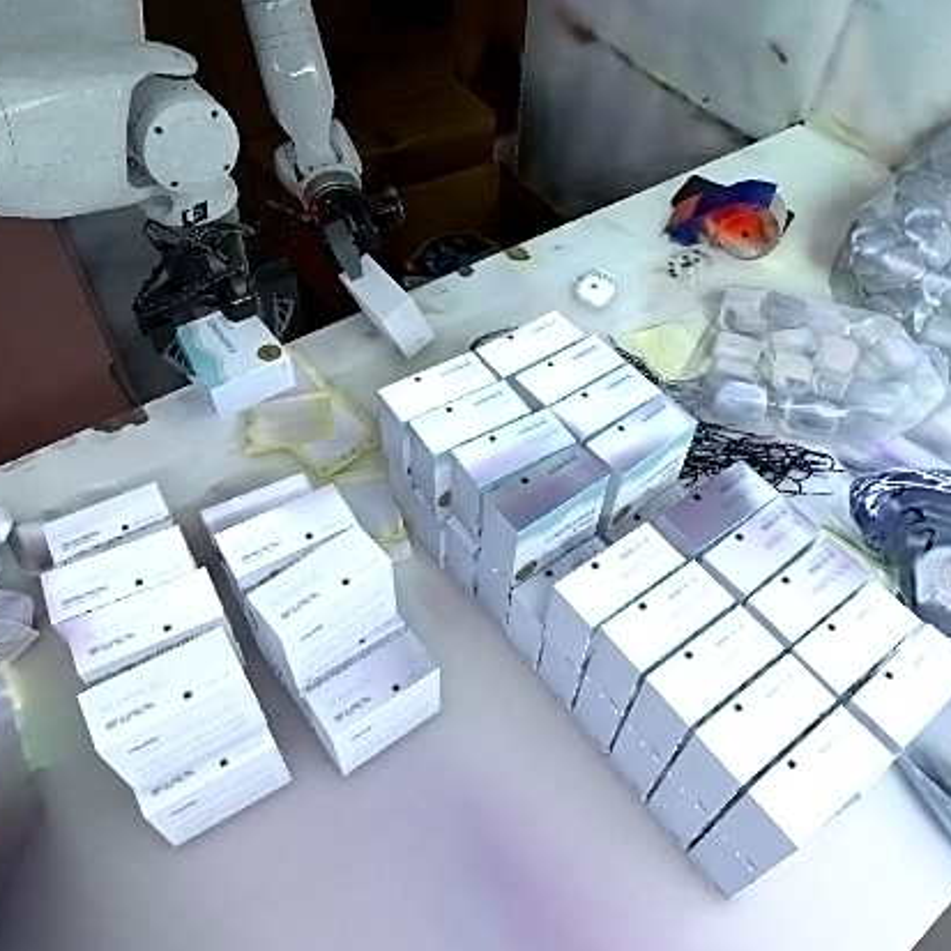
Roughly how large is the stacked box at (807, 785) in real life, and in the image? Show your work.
True size ≈ 13.0 cm
Endpoints: (739, 854), (865, 728)
Apparent size = sqrt((865 - 739)^2 + (854 - 728)^2) = 178 px
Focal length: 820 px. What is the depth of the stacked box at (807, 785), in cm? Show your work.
Depth = focal length * true size / apparent size = 820 * 13.0 / 178 = 59.9 cm
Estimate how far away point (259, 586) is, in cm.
64.5
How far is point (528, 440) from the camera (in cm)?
72.3
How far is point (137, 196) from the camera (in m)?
0.640
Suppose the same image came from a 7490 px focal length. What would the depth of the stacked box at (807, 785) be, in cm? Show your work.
Depth = focal length * true size / apparent size = 7490 * 13.0 / 178 = 547.0 cm
